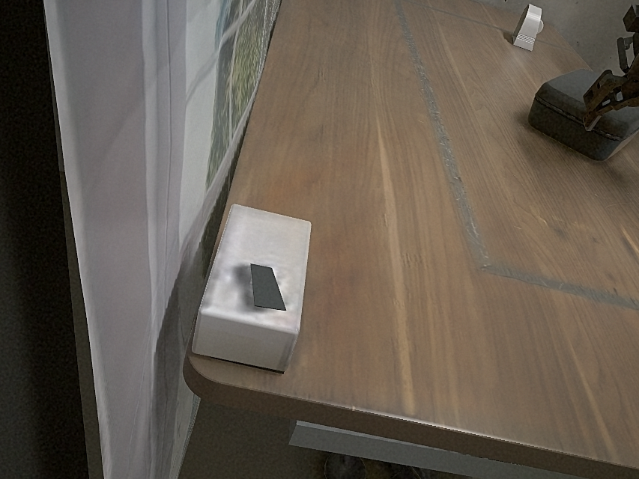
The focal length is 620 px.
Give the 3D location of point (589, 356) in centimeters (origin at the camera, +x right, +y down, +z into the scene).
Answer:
(25.3, 11.0, 57.3)

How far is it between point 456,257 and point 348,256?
0.13 m

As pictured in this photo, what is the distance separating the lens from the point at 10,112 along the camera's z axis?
0.23 metres

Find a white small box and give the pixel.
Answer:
(266, 248)

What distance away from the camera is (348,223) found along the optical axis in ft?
2.10

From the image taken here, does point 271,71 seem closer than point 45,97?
No

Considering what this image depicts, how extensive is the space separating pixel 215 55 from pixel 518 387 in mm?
375

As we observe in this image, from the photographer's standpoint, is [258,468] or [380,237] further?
[258,468]

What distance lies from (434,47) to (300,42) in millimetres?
329

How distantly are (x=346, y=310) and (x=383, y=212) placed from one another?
17.8 centimetres

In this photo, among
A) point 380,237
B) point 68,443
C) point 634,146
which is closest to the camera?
point 68,443

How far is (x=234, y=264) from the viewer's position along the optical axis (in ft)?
1.54

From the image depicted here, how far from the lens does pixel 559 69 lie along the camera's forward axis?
1370 mm

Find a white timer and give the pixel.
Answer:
(522, 38)

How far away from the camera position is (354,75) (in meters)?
0.99

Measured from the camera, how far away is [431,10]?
4.843 ft

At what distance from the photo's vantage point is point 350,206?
2.193 feet

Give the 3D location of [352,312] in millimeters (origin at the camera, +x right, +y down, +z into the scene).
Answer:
(28, 63, 532)

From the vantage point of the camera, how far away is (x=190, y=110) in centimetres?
47.0
